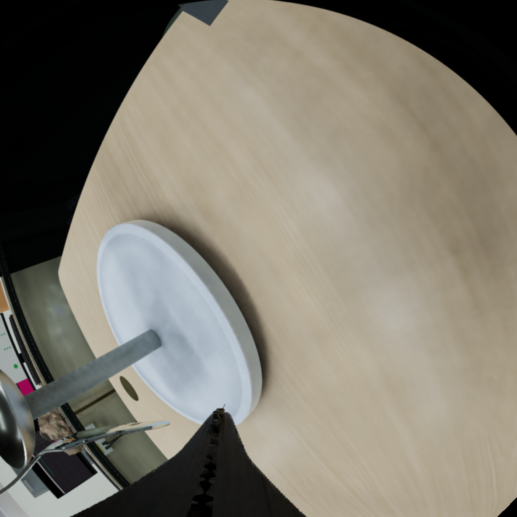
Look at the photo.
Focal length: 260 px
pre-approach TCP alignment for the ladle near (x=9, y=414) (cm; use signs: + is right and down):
(-14.5, +5.0)
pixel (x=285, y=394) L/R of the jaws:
right
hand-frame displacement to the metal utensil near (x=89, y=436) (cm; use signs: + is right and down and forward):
(-8.9, +6.0, +2.8)
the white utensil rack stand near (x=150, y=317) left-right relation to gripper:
left
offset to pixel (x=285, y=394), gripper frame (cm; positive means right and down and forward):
(+4.0, +5.3, +8.1)
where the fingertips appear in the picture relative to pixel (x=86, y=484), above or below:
above
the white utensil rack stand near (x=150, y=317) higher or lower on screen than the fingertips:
higher
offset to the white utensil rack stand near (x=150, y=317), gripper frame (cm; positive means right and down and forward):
(-7.0, +1.0, +12.7)
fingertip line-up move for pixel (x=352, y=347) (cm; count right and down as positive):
(+7.1, -0.1)
